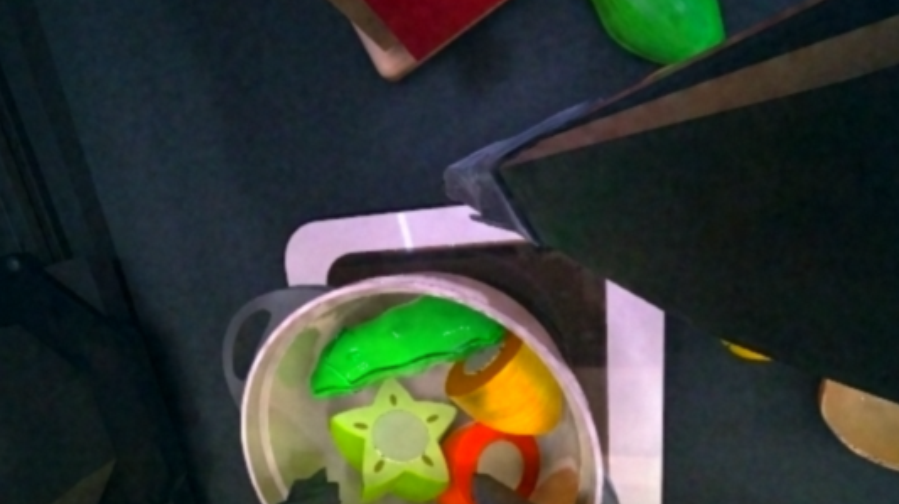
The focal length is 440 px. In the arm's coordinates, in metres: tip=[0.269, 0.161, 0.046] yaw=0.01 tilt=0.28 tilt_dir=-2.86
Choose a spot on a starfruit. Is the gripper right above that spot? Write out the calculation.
Starfruit: pixel (370, 434)
Going straight down, the gripper lands at: (411, 473)
Error right in the picture ≈ -0.017 m
Error up in the picture ≈ 0.009 m
Picture right, in the arm's axes = (cos(yaw), sin(yaw)) = (cos(0.01), sin(0.01)) = (1.000, 0.010)
Picture up, in the arm's axes = (-sin(yaw), cos(yaw)) = (-0.010, 1.000)
Move = error right × picture right + error up × picture up = -0.017 × (1.000, 0.010) + 0.009 × (-0.010, 1.000) = (-0.017, 0.009) m
New position = tip + move = (0.269, 0.161) + (-0.017, 0.009) = (0.252, 0.170) m
Distance to move = √((-0.017)² + 0.009²) = 0.019 m
Lined up (within 0.02 m)? 0.019 < 0.02, so yes
